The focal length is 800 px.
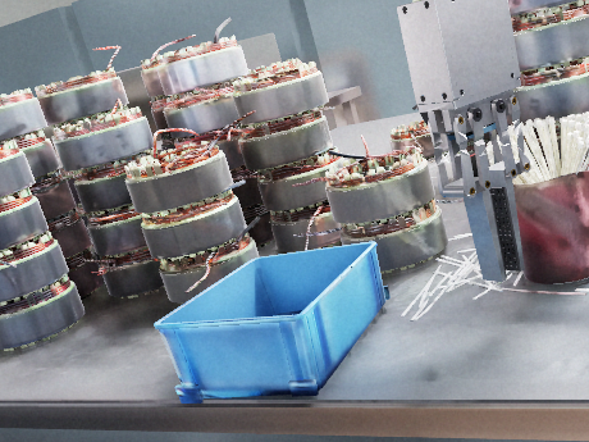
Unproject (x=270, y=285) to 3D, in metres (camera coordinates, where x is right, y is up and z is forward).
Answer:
(-0.024, -0.067, 0.840)

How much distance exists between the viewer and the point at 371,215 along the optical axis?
34.04 inches

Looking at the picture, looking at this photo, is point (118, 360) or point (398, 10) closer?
point (398, 10)

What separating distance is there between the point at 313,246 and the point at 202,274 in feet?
0.540

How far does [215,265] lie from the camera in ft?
3.122

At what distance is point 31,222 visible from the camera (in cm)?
100.0

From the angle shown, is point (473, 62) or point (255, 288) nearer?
point (473, 62)

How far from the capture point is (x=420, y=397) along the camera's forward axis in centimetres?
58.3

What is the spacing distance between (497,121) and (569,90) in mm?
239

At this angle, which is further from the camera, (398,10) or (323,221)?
(323,221)

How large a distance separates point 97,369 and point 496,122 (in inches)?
19.11

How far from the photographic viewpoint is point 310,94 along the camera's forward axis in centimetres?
103.2

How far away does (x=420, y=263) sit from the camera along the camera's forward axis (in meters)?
0.890

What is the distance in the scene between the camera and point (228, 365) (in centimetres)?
67.3

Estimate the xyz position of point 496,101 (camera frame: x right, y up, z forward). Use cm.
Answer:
(15.8, 9.3, 61.9)

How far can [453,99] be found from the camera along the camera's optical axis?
1.920 ft

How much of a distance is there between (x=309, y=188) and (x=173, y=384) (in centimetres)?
36.7
